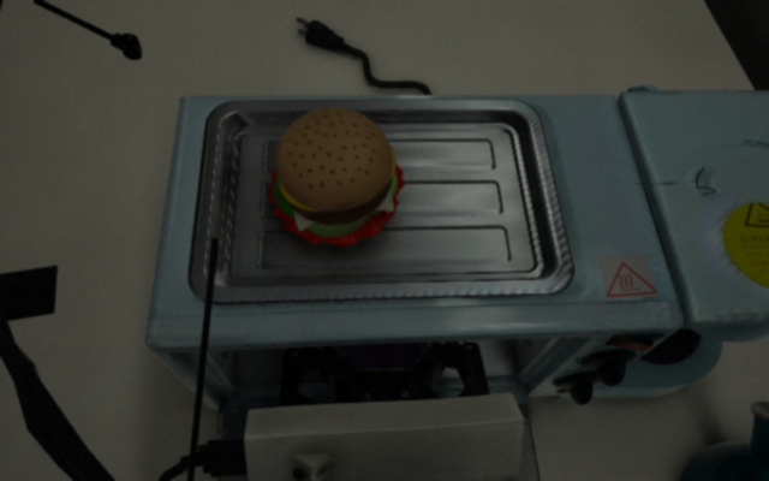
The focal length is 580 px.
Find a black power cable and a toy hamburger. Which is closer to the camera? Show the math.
Black power cable: pixel (326, 36), depth ~ 69.6 cm
Toy hamburger: pixel (322, 194), depth ~ 30.9 cm
Depths: 30.9 < 69.6
Closer: toy hamburger
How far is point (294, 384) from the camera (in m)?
0.39
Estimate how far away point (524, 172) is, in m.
0.39
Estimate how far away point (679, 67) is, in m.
0.72
